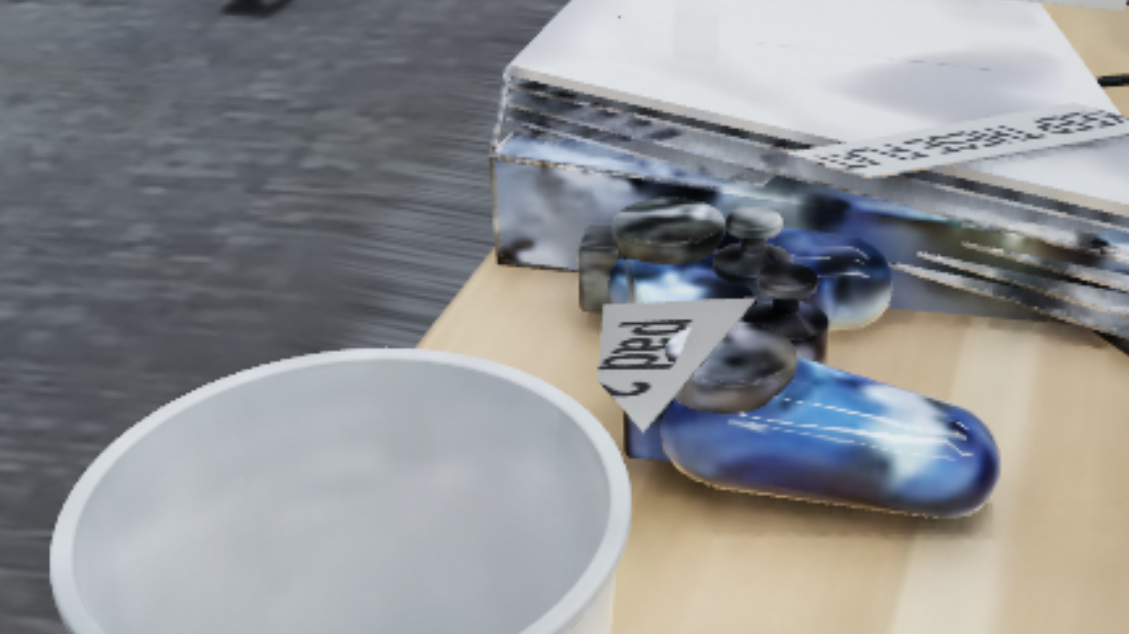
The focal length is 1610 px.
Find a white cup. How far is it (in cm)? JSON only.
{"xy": [407, 569], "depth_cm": 34.6}
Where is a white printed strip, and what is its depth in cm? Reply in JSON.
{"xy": [891, 155], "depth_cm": 53.1}
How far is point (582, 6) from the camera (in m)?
0.610
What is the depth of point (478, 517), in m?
0.336
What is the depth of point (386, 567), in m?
0.346
